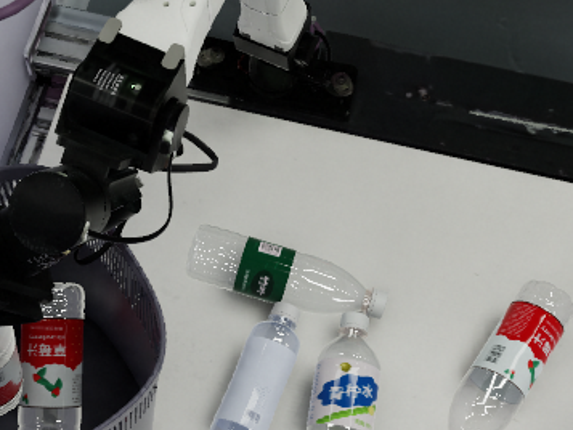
Q: So how far is the pale blue plastic bottle @ (249, 417) from point (430, 145)?
(1) 421 mm (2) 268 mm
A: (1) 421 mm
Q: What's farther from the viewpoint: the pale blue plastic bottle @ (249, 417) or point (430, 145)?
(1) the pale blue plastic bottle @ (249, 417) (2) point (430, 145)
A: (2) point (430, 145)
Q: I'd like the distance from the camera to point (337, 405).
(1) 2176 mm (2) 1007 mm (3) 1480 mm
A: (2) 1007 mm
Q: Of the two, point (493, 174) and point (283, 7), which is closest to the camera?
(1) point (493, 174) (2) point (283, 7)
A: (2) point (283, 7)
